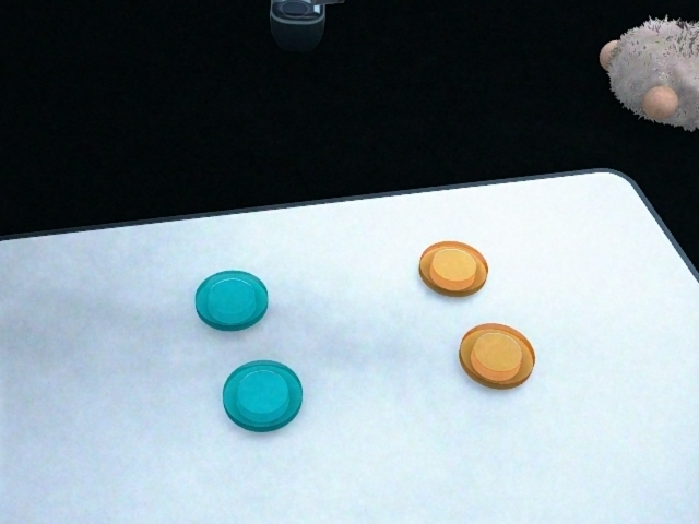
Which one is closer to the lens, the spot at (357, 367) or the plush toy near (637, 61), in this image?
The spot at (357, 367)
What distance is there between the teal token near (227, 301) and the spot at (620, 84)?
24.2 centimetres
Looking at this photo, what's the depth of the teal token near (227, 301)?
32.3 centimetres
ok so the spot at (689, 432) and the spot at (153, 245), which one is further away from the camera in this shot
The spot at (153, 245)
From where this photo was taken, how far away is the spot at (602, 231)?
37.2 centimetres
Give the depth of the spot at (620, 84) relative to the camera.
43.1 centimetres
